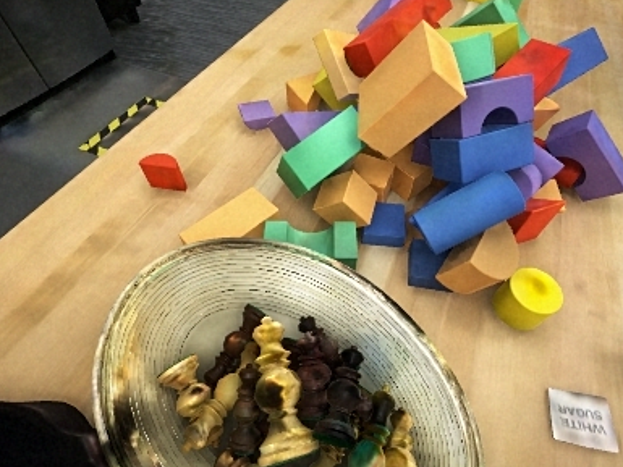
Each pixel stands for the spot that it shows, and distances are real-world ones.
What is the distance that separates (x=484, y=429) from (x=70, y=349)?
0.298 metres

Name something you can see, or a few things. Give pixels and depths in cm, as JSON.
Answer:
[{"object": "green block", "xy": [293, 168], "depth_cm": 28.6}, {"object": "purple block", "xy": [580, 131], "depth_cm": 30.7}]

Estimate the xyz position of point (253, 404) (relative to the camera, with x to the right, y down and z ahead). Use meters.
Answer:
(-0.034, 0.101, 0.232)

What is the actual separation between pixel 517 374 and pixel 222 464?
0.678ft

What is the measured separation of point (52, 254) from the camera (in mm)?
332

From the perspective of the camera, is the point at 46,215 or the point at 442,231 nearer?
the point at 442,231

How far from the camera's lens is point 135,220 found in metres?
0.351

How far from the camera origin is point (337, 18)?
23.06 inches

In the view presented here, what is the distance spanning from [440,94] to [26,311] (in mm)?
356

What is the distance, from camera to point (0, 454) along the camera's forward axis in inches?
6.72

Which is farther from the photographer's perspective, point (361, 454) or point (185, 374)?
point (185, 374)

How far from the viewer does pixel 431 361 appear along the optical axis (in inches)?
8.75

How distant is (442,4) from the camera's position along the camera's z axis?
39.3 centimetres

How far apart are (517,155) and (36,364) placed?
1.302ft

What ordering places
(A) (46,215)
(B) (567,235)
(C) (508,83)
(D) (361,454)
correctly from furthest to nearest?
(A) (46,215), (B) (567,235), (C) (508,83), (D) (361,454)

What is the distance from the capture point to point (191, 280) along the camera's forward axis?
277mm

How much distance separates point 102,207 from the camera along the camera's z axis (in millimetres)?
361

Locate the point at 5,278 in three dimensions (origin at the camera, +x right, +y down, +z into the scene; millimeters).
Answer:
(-254, 34, 320)
